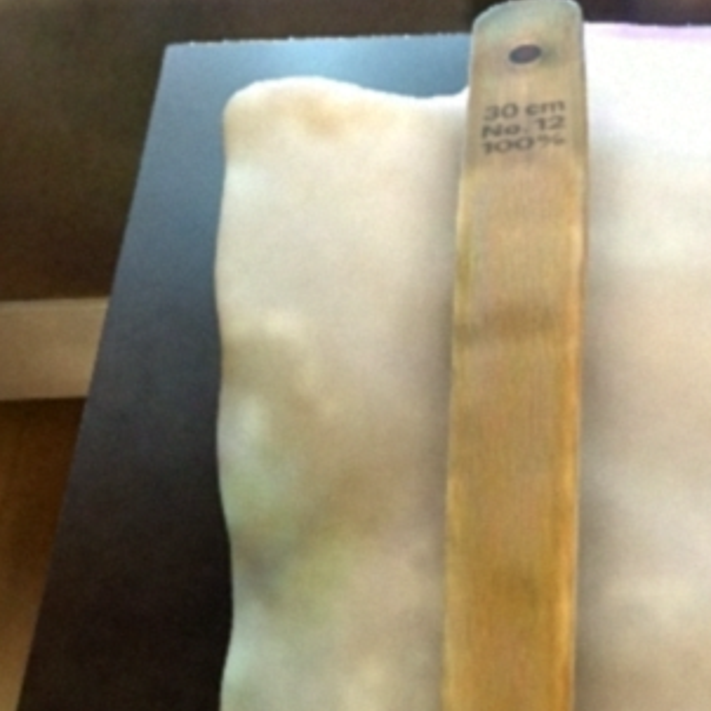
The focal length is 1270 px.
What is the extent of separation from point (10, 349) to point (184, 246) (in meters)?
0.996

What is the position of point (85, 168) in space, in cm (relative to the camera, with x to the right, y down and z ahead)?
(-22.4, -15.6, 109.5)

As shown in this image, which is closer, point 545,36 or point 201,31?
point 545,36

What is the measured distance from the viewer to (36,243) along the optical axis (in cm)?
116.0

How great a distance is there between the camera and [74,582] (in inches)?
9.03

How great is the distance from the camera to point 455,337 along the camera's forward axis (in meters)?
0.194

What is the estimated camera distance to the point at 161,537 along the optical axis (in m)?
0.234

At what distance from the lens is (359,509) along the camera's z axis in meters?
0.199

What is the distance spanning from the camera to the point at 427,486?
0.645 feet

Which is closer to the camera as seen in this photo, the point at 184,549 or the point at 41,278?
the point at 184,549

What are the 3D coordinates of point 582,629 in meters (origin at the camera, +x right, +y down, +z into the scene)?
(0.032, 0.038, 0.176)

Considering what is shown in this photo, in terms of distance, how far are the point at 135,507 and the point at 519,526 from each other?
0.313ft

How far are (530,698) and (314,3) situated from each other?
87.7cm

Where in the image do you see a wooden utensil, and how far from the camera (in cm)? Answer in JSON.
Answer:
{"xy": [502, 234], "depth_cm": 20.7}

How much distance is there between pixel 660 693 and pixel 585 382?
5.5cm

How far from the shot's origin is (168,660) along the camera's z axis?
217 millimetres

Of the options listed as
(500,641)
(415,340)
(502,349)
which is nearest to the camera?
(500,641)

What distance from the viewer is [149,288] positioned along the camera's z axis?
27.9 cm
